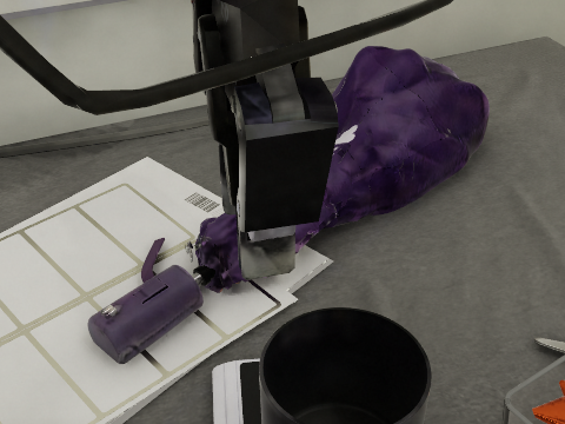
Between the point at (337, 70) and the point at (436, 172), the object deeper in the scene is the point at (337, 70).
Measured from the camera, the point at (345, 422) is 0.442m away.
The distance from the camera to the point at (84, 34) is 0.739m.
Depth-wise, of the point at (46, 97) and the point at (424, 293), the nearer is the point at (424, 293).
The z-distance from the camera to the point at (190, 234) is 0.649m.
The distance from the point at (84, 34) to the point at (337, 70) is 0.277m.
